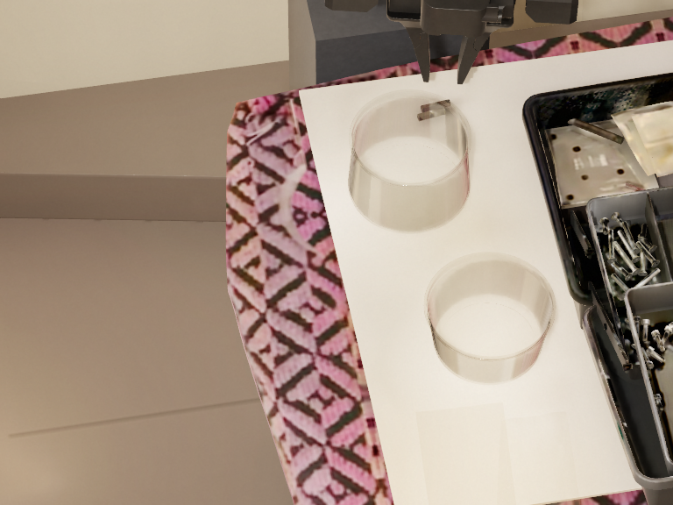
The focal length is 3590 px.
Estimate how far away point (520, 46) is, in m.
2.800
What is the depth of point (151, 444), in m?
3.480
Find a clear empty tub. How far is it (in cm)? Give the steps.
Pixel: (497, 313)
Opposite edges: (489, 251), (489, 384)
Size in the image = 384 - 251 = 133 px
True size: about 9.8 cm
Depth = focal length * true size / size in the image = 3590 * 9.8 / 133 = 264.5 cm
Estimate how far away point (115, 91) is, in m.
3.643
